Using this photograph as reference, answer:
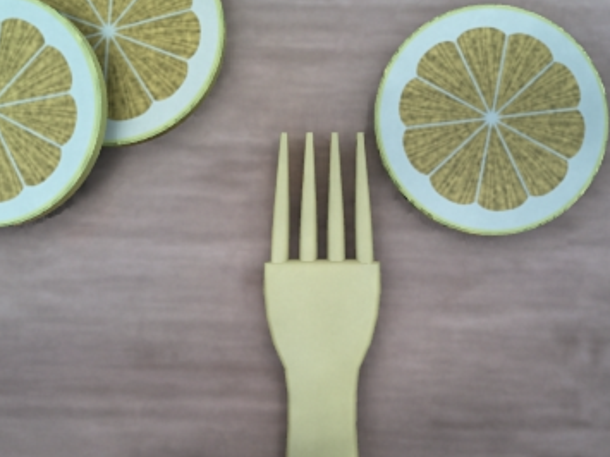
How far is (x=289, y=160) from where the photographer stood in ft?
0.528

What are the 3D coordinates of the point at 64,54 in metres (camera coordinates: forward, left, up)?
(0.154, 0.057, 0.042)

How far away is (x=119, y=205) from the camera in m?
0.163

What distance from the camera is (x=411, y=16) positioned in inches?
6.33

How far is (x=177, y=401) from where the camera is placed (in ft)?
0.526

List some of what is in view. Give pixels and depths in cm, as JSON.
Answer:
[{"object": "yellow fork", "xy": [320, 432], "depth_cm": 15.2}, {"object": "lemon slice", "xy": [483, 127], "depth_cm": 15.4}]

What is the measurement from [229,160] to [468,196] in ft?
0.198

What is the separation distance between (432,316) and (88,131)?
0.095 m

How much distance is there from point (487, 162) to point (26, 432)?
131 millimetres

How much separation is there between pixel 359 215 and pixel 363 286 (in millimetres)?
17

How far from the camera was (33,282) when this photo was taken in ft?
0.537

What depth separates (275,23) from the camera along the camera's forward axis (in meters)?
0.163

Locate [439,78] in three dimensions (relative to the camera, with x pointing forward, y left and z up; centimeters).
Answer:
(15.5, -3.3, 3.7)

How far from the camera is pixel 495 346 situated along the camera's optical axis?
0.156 metres

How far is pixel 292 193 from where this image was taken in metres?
0.161
